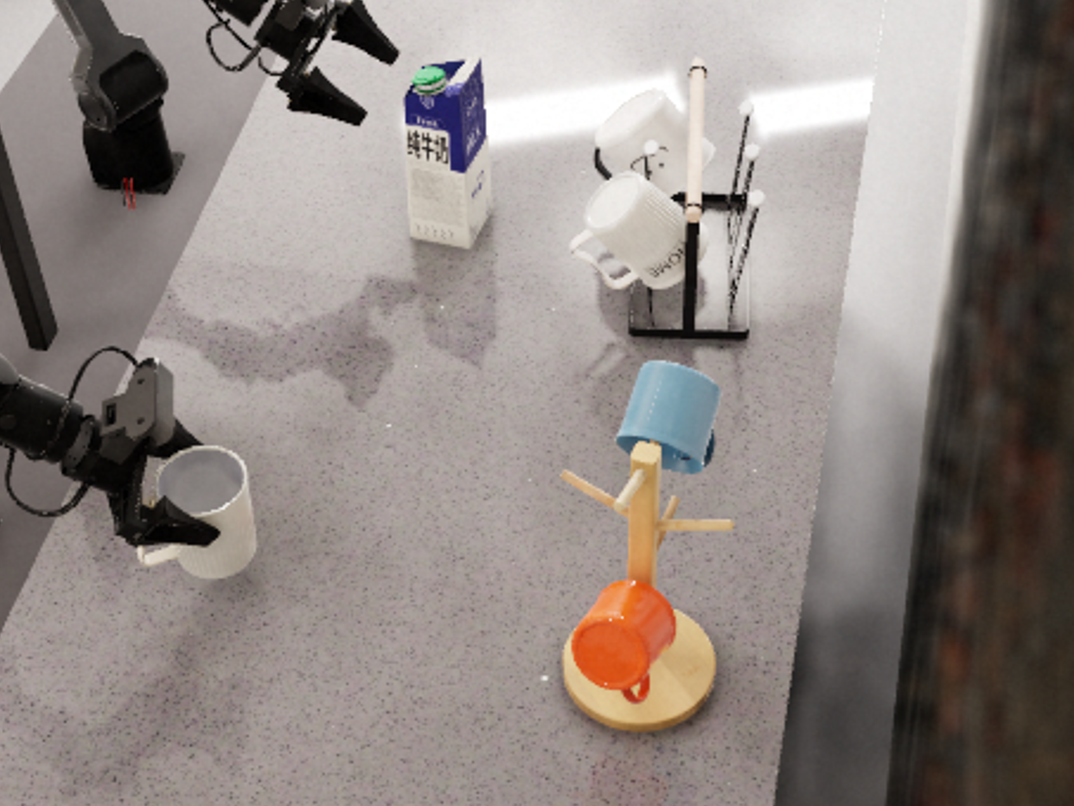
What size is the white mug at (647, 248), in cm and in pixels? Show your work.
Physical size ≈ 12.3 cm
Endpoints: (590, 201), (684, 278)
Size in pixels = √((684 - 590)² + (278 - 201)²) = 122 px
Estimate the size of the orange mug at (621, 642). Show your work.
Physical size ≈ 9.3 cm
Endpoints: (599, 687), (649, 586)
Size in pixels = √((649 - 599)² + (687 - 586)²) = 113 px
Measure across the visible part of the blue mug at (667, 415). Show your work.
Physical size ≈ 7.1 cm
Endpoints: (628, 401), (713, 431)
Size in pixels = √((713 - 628)² + (431 - 401)²) = 90 px
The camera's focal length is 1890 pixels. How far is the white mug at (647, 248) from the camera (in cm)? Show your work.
Depth = focal length · physical size / size in pixels = 1890 · 12.3 / 122 = 190.5 cm
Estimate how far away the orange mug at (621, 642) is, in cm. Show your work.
Depth = focal length · physical size / size in pixels = 1890 · 9.3 / 113 = 155.5 cm
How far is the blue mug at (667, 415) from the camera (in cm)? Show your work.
Depth = focal length · physical size / size in pixels = 1890 · 7.1 / 90 = 149.1 cm
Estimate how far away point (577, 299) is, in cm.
199.8
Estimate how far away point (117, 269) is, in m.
2.17
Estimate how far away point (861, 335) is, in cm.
313.6
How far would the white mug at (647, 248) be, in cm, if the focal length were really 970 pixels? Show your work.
Depth = focal length · physical size / size in pixels = 970 · 12.3 / 122 = 97.8 cm
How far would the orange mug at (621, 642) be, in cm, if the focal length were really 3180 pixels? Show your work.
Depth = focal length · physical size / size in pixels = 3180 · 9.3 / 113 = 261.7 cm
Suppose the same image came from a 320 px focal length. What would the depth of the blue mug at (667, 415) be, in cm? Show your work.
Depth = focal length · physical size / size in pixels = 320 · 7.1 / 90 = 25.2 cm
